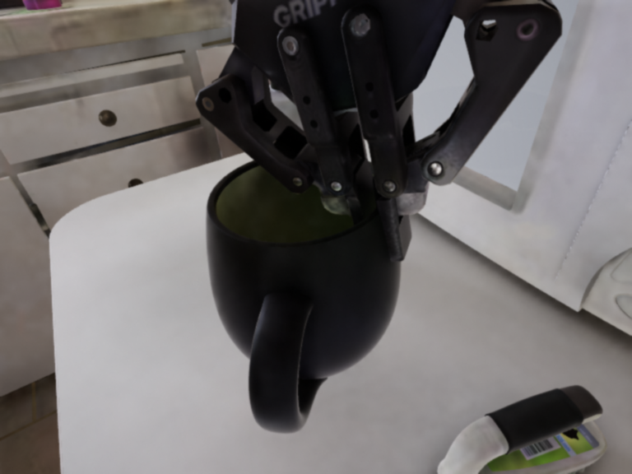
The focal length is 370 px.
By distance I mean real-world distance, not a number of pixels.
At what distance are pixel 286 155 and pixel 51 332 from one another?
1.178m

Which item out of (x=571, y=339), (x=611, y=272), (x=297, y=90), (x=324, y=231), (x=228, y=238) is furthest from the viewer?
(x=571, y=339)

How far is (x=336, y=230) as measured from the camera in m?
0.251

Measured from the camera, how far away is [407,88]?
0.416 feet

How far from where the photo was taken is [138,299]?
387 millimetres

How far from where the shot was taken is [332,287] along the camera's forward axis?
155 millimetres

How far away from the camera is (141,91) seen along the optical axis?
0.864m

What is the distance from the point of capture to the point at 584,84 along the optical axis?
0.252 meters

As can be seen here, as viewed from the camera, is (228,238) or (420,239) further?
(420,239)

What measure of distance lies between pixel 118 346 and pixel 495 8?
0.369 meters

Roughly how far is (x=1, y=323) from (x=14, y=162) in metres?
0.445

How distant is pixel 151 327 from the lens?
14.04 inches

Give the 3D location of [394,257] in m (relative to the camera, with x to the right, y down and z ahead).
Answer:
(0.036, 0.009, 0.169)

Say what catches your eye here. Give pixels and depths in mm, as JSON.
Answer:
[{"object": "black mug", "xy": [320, 313], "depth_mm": 160}]

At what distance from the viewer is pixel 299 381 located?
19.3cm

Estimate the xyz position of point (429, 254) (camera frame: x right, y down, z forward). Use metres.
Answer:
(0.125, 0.020, 0.412)

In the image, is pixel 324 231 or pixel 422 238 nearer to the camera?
pixel 324 231

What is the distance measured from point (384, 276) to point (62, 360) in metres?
0.318
